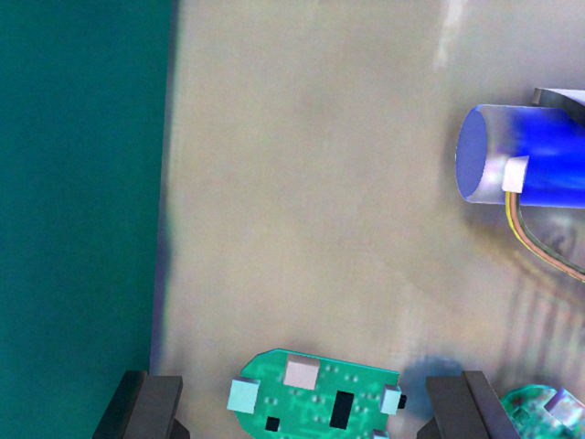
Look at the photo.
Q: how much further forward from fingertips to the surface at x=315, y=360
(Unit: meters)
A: 0.007 m.
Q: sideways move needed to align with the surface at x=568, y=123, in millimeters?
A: 48 mm to the right.
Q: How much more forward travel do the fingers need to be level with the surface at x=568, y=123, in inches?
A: 0.3 in.
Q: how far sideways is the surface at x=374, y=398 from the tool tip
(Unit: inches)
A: 0.7 in to the right.
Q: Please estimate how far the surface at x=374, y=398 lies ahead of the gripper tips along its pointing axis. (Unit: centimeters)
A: 0.6 cm.
